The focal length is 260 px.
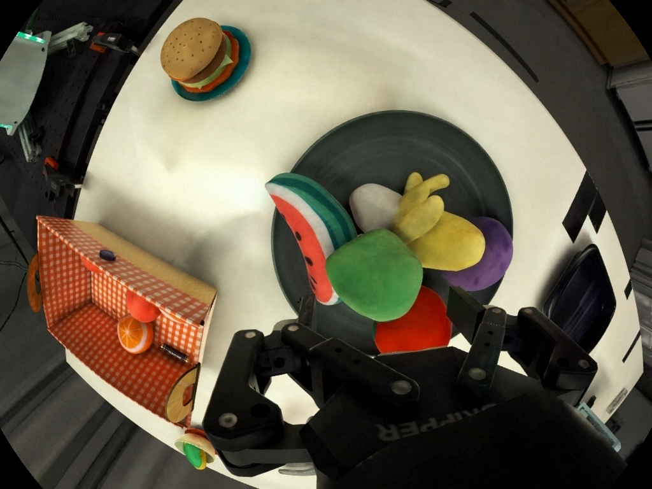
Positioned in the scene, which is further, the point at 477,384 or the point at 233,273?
the point at 233,273

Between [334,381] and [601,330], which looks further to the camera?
[601,330]

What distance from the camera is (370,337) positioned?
272 millimetres

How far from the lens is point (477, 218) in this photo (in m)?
0.215

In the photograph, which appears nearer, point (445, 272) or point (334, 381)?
point (334, 381)

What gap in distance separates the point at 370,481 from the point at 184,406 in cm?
24.9

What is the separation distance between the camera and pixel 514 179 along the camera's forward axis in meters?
0.245

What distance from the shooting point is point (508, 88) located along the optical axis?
219 mm

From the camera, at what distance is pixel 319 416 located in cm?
6.3

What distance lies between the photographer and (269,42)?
217 mm

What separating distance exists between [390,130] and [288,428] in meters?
0.242

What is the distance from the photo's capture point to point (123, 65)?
21.7 cm

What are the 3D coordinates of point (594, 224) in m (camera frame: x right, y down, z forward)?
(0.433, -0.032, 0.253)

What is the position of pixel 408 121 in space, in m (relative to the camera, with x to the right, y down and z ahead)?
(0.077, -0.115, 0.213)

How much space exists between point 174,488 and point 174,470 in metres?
0.086

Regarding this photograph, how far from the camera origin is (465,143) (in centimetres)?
21.3

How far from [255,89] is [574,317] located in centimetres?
58.6
